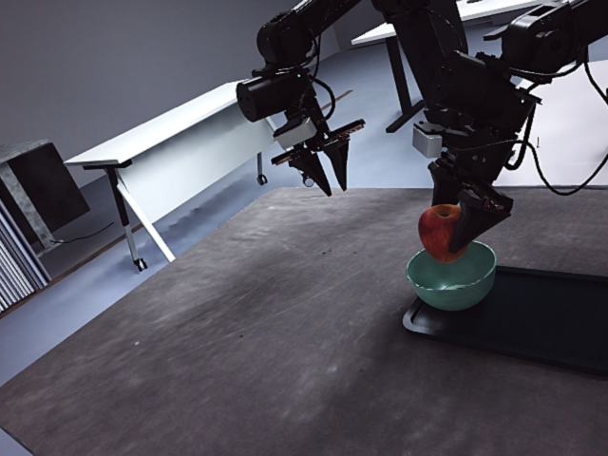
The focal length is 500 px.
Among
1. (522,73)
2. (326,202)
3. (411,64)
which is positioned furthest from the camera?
(326,202)

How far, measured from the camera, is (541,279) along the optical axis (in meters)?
0.673

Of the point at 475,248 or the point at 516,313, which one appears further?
the point at 475,248

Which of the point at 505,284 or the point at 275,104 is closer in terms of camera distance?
the point at 505,284

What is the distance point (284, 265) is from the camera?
948mm

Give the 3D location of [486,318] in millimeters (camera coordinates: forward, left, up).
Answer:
(642, -238, -118)

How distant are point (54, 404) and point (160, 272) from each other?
359 mm

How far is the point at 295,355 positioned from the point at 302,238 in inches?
13.81

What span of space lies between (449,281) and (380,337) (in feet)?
0.441

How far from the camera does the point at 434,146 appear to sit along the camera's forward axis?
1.835 ft

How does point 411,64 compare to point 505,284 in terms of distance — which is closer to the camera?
point 505,284

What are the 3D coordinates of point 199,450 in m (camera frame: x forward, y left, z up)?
(0.612, 0.126, -0.268)

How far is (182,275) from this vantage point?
105.0cm

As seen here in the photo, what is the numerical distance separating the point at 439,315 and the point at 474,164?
21.4cm

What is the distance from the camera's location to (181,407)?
692 mm

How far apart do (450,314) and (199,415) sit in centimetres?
35.8

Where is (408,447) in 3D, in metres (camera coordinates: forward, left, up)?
(0.519, -0.110, -0.229)

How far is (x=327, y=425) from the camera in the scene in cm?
58.1

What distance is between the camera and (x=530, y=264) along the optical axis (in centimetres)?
71.6

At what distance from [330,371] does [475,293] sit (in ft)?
0.700

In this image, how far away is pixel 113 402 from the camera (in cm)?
75.0

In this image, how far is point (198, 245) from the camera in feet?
3.803

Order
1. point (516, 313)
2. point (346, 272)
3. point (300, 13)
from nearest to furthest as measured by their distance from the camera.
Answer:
point (516, 313) → point (300, 13) → point (346, 272)
